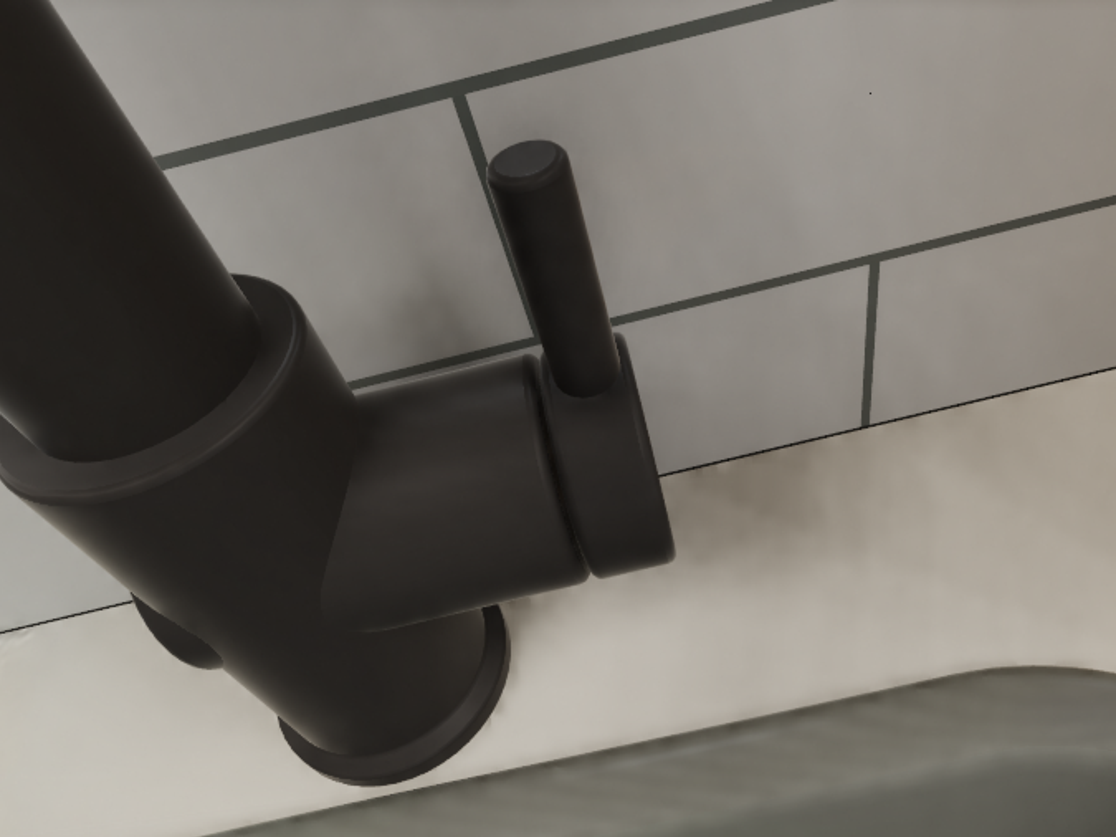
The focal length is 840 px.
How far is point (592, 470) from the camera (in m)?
0.09
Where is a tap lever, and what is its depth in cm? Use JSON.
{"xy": [538, 212], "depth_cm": 7.3}
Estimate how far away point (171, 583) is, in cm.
8.4
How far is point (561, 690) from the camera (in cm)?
12.7
